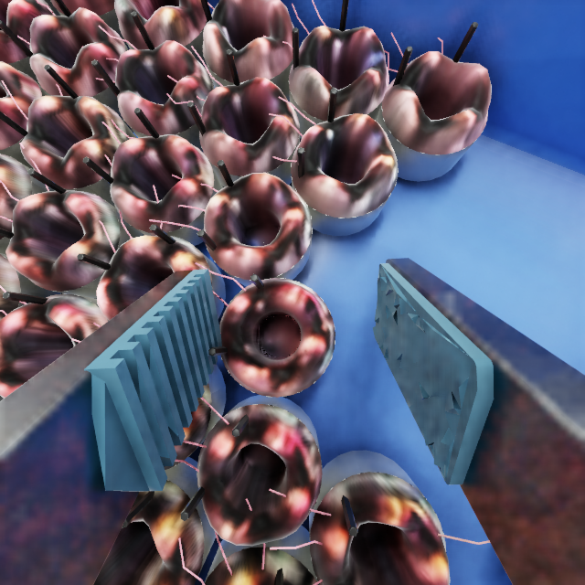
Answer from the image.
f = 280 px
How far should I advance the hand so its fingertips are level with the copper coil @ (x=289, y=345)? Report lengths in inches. 0.6 in.
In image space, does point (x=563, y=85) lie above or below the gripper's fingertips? Above.
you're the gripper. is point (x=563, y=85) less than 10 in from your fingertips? Yes.
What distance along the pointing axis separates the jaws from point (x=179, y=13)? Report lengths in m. 0.062 m.
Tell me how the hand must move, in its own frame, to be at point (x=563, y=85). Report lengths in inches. Right by 3.4 in, then up by 2.4 in, then forward by 1.6 in.
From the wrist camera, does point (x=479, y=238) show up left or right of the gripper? Right.
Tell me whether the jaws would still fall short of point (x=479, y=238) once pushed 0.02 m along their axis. Yes.
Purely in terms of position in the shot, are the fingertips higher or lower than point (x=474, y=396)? Higher.
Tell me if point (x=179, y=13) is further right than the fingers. No.
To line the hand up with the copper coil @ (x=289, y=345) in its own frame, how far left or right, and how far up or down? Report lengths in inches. Left by 0.1 in, then down by 0.9 in.
